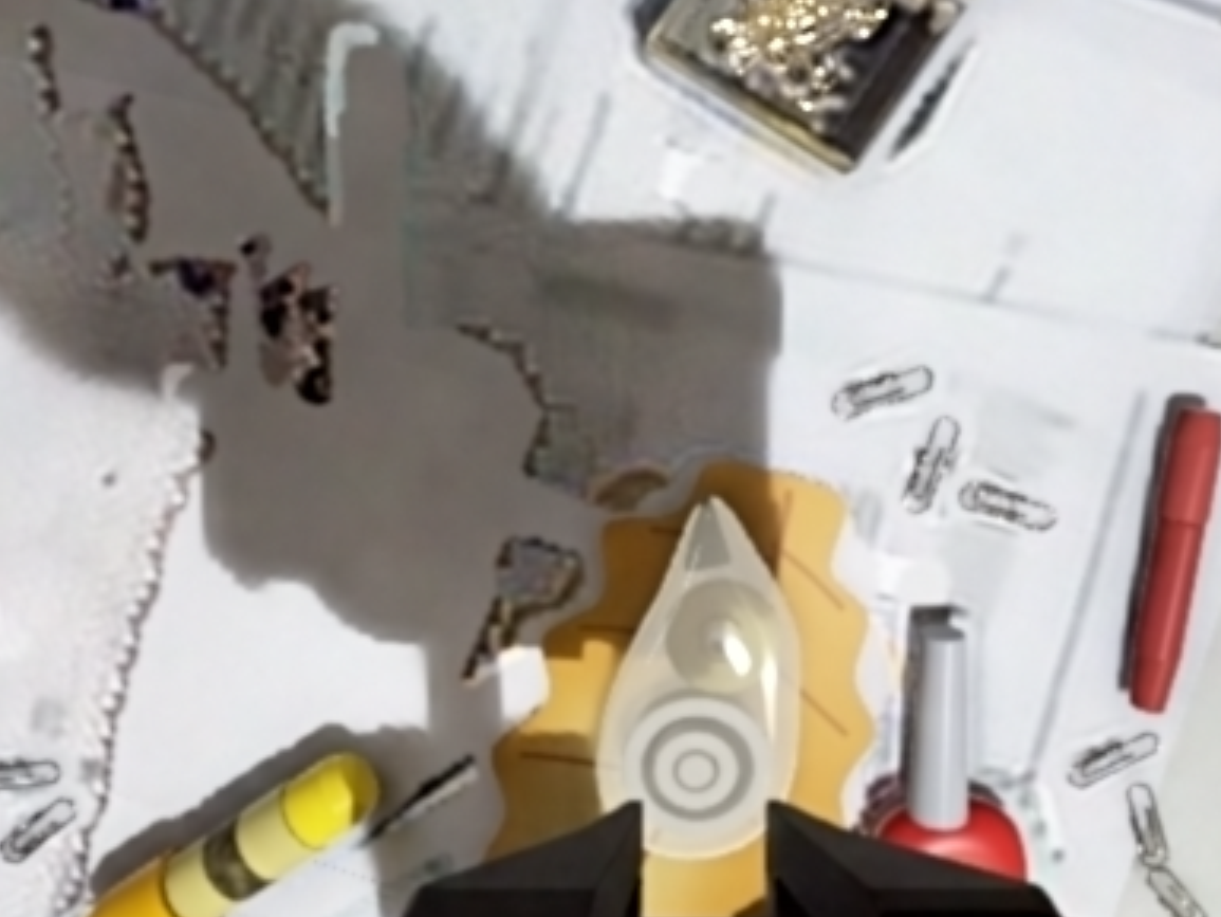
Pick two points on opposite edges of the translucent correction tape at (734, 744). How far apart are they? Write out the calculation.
Physical size ≈ 4.0 cm
Edge pixels: (631, 649), (798, 727)
Size in pixels = sqrt((798 - 631)^2 + (727 - 649)^2) = 184 px
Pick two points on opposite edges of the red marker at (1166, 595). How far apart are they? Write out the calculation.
Physical size ≈ 6.8 cm
Edge pixels: (1144, 710), (1202, 409)
Size in pixels = sqrt((1202 - 1144)^2 + (710 - 409)^2) = 307 px
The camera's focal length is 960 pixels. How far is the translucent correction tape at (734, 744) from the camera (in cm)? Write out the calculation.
Distance = focal length * physical size / size in pixels = 960 * 4.0 / 184 = 20.9 cm
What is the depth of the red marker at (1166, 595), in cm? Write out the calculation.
Distance = focal length * physical size / size in pixels = 960 * 6.8 / 307 = 21.3 cm
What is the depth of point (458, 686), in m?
0.221
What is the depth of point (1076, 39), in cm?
19.8
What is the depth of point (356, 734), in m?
0.223
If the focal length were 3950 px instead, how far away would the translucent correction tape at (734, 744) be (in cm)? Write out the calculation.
Distance = focal length * physical size / size in pixels = 3950 * 4.0 / 184 = 85.9 cm
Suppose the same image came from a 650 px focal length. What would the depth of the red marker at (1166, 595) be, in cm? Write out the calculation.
Distance = focal length * physical size / size in pixels = 650 * 6.8 / 307 = 14.4 cm
